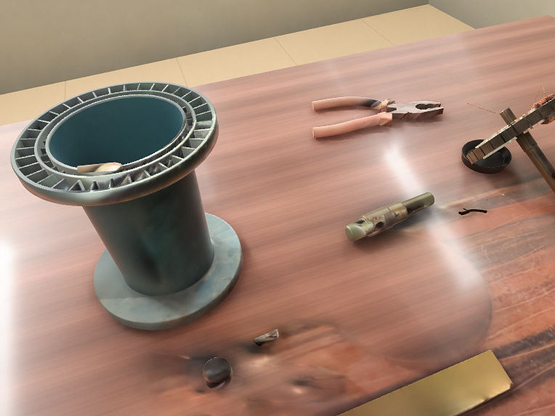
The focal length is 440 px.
Can you tell how much farther the camera is from the pliers at [383, 119] than from the slotted disc at [540, 111]? (in inches)
=> 7.4 inches
Compute the depth of the large grey blue spool at [156, 279] in camera coordinates. (in inches)
=> 16.5 inches
Need depth of the spot at pixel [431, 107] from the camera. (in inches)
=> 25.8 inches
whats closer to the camera the spot at pixel [188, 194] or the spot at pixel [216, 234]
=> the spot at pixel [188, 194]
What's the distance to the spot at pixel [268, 337] from the camera position? (in inches)
=> 15.9 inches
Is the spot at pixel [59, 180] nearer to the point the photo was taken from than the spot at pixel [85, 145]? Write 1 for yes and 0 for no.
=> 1
Compute the depth of the spot at pixel [185, 267] in camera coordinates. (in inches)
=> 16.6 inches
